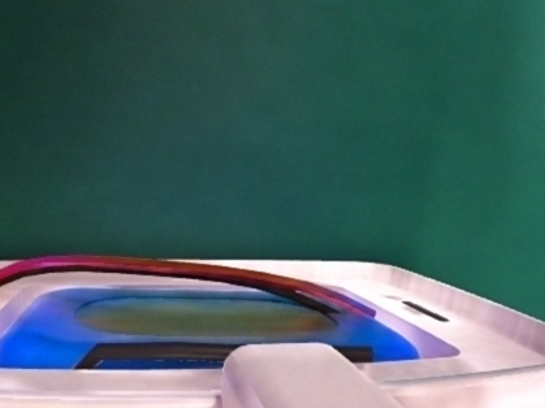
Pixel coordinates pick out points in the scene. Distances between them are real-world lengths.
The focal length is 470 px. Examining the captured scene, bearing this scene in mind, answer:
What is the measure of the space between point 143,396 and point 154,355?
13 millimetres

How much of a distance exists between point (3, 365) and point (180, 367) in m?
0.02

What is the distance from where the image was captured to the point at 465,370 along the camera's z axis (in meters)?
0.05

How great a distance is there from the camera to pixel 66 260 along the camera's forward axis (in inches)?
2.77

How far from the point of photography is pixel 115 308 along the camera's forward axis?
2.61 inches

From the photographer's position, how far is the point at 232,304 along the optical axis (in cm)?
7.5

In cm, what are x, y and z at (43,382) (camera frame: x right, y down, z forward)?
(-2.0, 1.6, 3.6)

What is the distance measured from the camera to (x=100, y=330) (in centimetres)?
5.5

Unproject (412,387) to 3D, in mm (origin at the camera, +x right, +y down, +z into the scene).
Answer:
(12, 14, 35)

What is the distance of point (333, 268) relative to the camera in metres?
0.10

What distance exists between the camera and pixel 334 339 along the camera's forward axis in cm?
5.9

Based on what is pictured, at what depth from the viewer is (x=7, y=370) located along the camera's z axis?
38 mm

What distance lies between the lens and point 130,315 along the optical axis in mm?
63

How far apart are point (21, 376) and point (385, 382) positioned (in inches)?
1.28

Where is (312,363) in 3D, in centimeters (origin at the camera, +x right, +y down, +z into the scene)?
(0.3, 1.0, 2.9)
